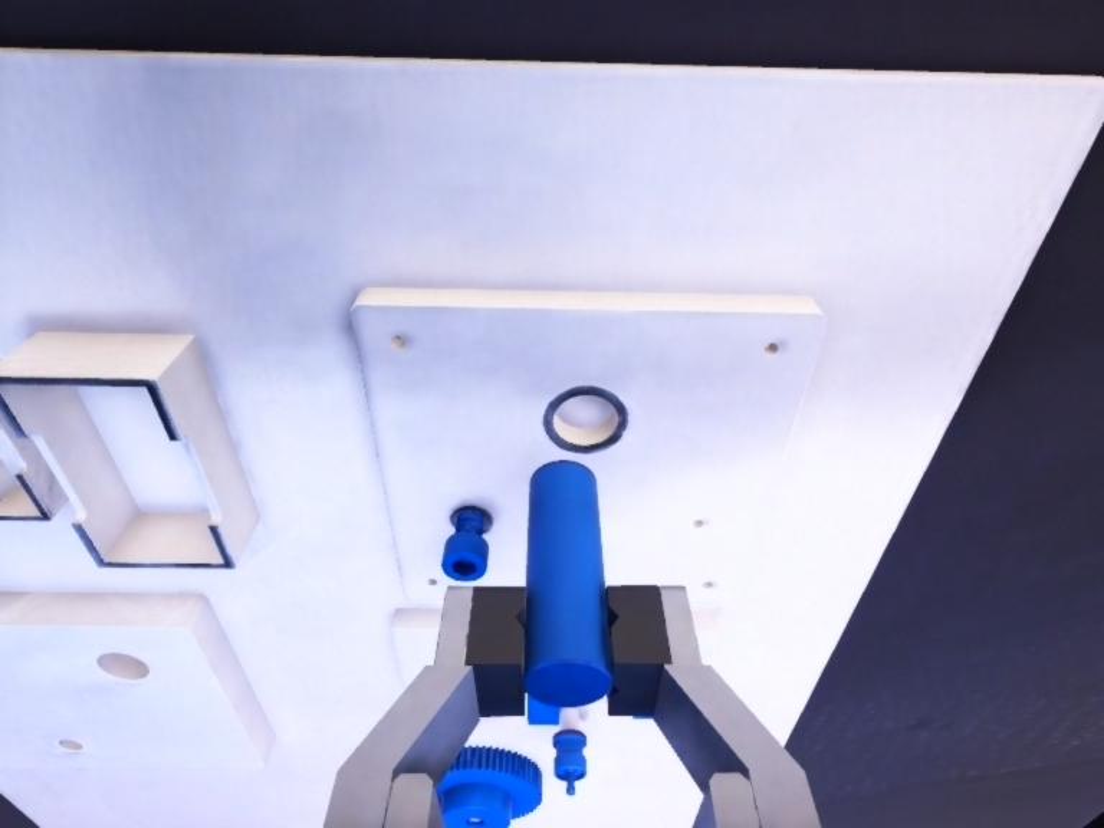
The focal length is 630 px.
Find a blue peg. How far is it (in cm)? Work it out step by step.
Pixel: (572, 513)
Edge pixels: (567, 460), (567, 706)
Span in pixels = 706 - 460 = 246 px
Physical span: about 5.0 cm
Distance from the camera = focal length * physical span / span in pixels = 630 * 5.0 / 246 = 12.8 cm
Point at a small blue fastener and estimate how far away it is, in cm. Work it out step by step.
Pixel: (462, 562)
Edge pixels: (465, 510), (465, 582)
Span in pixels = 582 - 510 = 72 px
Physical span: about 2.1 cm
Distance from the camera = focal length * physical span / span in pixels = 630 * 2.1 / 72 = 18.4 cm
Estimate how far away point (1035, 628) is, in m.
0.247
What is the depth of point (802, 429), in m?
0.178
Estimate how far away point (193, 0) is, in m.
0.122
